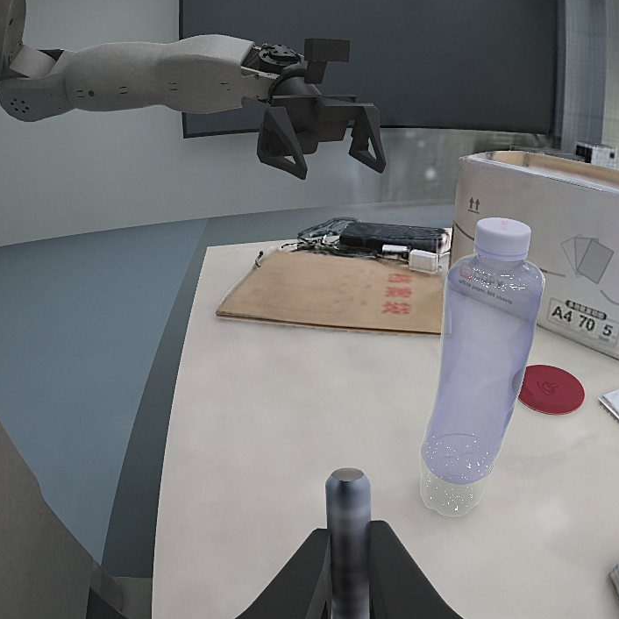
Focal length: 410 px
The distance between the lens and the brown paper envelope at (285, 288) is 66.9 centimeters.
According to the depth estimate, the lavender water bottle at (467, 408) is 22.6 centimeters from the camera.
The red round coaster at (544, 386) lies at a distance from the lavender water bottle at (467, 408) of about 25.3 centimeters.
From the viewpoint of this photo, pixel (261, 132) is 39.2 centimeters away.
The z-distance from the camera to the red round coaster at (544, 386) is 40.8 centimeters.
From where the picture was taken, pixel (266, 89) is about 46.3 centimeters away.
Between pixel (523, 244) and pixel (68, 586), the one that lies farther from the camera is pixel (68, 586).
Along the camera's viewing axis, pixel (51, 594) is 25.1 centimeters out.
